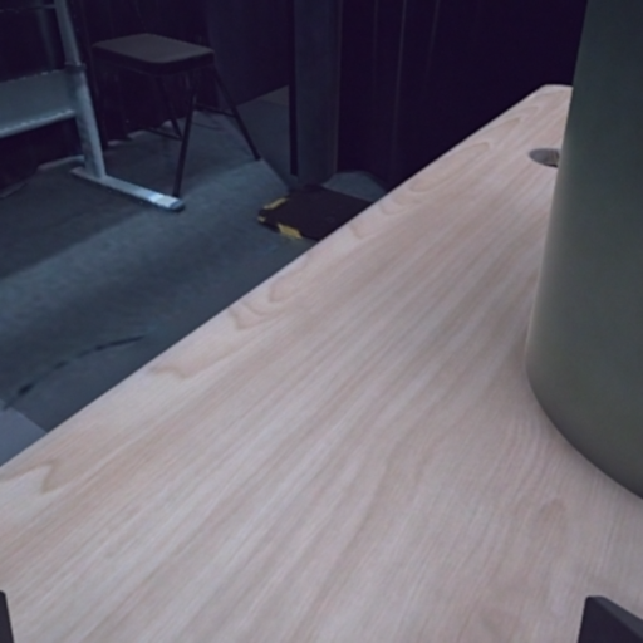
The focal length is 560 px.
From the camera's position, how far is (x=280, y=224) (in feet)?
5.641

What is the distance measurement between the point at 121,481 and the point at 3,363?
116.6cm

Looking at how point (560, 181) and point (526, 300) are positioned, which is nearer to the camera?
point (560, 181)

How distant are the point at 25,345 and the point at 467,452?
4.126ft

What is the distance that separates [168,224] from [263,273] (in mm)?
418

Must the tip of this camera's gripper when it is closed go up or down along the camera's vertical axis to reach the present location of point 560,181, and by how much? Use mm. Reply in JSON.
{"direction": "up", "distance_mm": 107}

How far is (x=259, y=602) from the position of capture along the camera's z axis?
0.182 metres

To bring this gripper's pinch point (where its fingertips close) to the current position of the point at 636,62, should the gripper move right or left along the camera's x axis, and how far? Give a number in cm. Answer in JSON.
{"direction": "right", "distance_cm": 9.4}

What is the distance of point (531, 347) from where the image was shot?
25.9 cm

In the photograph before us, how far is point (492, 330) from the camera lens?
0.298 metres

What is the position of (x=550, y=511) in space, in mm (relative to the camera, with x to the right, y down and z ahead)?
(87, 72, 210)

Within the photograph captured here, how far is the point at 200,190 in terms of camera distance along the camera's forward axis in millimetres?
1927

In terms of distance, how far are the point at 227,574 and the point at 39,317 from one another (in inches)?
52.22

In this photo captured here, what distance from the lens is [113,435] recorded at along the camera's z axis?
0.237m

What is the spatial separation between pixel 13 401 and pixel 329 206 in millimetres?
1097

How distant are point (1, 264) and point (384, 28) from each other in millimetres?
1295

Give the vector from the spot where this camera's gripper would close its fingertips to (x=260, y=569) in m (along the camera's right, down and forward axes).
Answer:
(-0.017, 0.033, 0.093)

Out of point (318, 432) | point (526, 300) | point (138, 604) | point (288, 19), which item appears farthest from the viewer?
point (288, 19)

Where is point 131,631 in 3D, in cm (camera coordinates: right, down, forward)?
(-6.0, 9.7, 17.4)

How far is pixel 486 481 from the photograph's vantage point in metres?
0.221

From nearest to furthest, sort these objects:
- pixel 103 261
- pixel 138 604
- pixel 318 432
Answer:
1. pixel 138 604
2. pixel 318 432
3. pixel 103 261

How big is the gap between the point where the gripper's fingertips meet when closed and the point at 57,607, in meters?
0.122

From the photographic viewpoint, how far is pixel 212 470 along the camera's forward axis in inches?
8.78

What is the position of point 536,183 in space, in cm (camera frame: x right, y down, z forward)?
(17.5, -11.2, 45.2)

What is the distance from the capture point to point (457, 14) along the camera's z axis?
4.810 ft

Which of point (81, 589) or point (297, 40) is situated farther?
point (297, 40)

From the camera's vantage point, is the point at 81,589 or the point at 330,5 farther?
the point at 330,5
